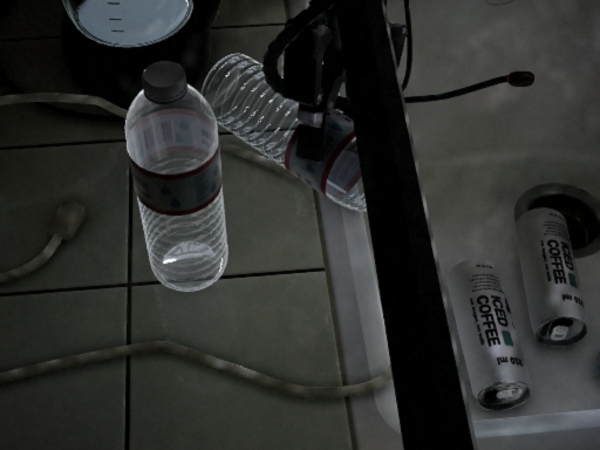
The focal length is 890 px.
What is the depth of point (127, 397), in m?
0.635
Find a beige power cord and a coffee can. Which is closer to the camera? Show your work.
Beige power cord: at (69, 361), depth ≈ 64.4 cm
Coffee can: at (504, 379), depth ≈ 86.7 cm
Comparison: 64.4 < 86.7
Closer: beige power cord
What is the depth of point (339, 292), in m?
0.694
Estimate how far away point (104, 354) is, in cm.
64.8
